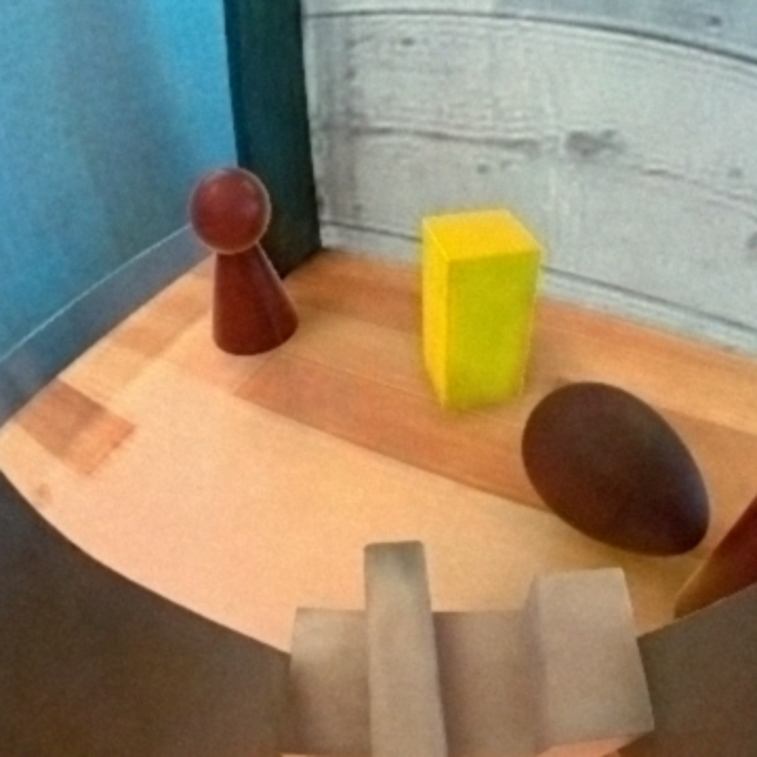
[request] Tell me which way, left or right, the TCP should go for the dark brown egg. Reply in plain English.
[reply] right
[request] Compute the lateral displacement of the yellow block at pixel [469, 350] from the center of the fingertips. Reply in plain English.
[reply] 10 mm right to line up with the yellow block at pixel [469, 350].
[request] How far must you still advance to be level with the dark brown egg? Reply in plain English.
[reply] About 33 mm.
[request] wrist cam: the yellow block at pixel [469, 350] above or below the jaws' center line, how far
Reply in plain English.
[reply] I'd say 55 mm up.
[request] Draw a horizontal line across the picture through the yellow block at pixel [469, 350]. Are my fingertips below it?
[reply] Yes.
